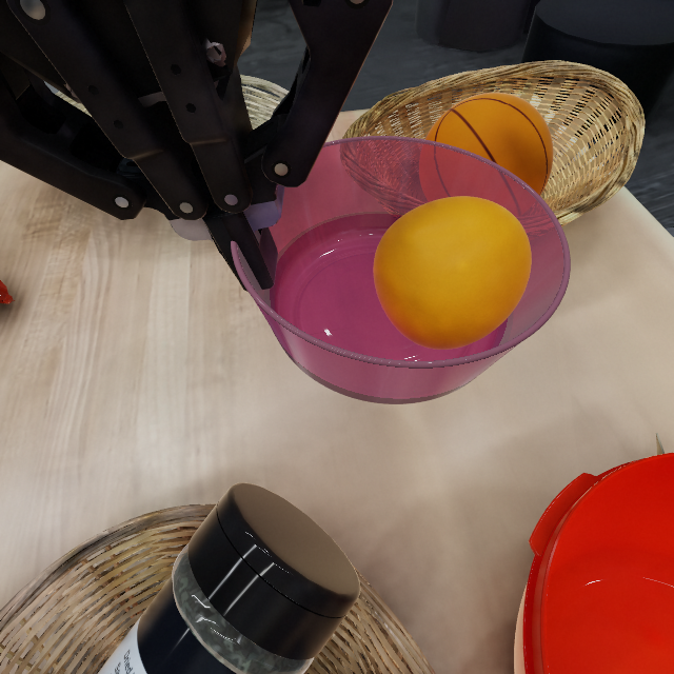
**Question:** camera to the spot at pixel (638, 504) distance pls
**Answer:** approximately 18.4 centimetres

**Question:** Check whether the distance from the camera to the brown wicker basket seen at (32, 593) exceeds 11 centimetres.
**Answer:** yes

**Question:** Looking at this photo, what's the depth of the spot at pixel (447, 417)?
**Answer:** approximately 25.9 centimetres

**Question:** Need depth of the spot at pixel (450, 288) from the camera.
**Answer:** approximately 15.2 centimetres

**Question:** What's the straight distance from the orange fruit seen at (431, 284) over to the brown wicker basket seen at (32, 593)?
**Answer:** approximately 17.1 centimetres

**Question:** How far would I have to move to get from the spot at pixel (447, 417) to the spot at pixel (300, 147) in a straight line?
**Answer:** approximately 17.7 centimetres

